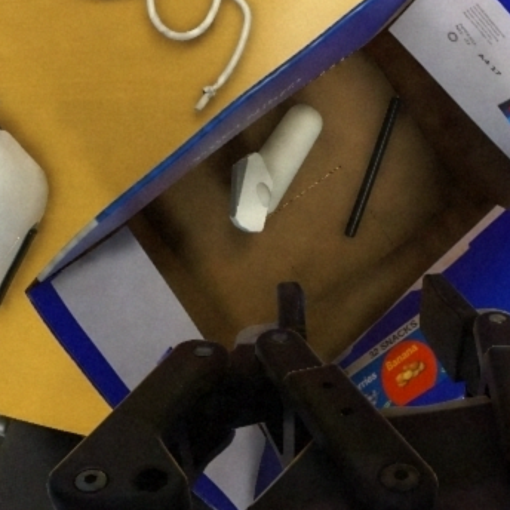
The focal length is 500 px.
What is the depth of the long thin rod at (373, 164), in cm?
41.5
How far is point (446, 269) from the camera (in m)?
0.264
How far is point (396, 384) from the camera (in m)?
0.227
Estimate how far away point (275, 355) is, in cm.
10.9
